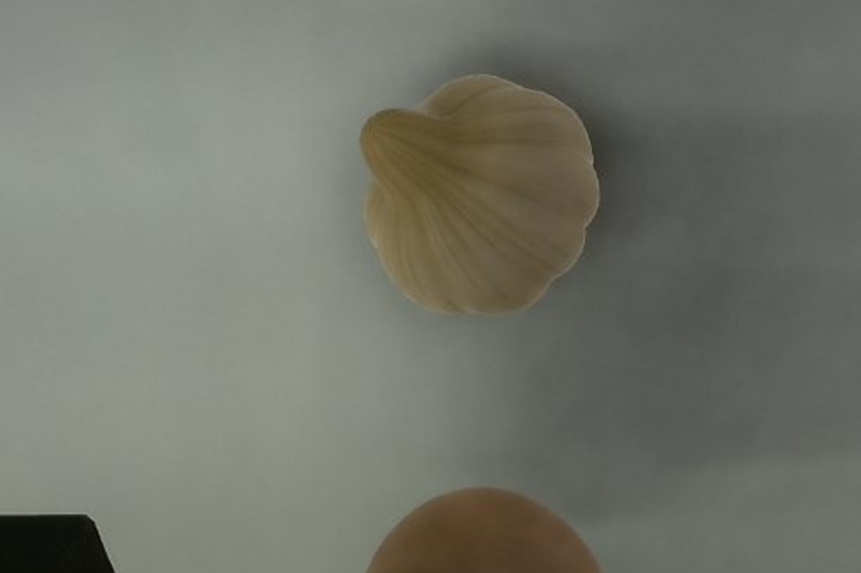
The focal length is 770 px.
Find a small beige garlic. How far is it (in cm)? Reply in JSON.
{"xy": [497, 206], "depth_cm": 12.7}
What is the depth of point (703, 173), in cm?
16.9
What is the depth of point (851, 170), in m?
0.168
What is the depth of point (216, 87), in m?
0.165
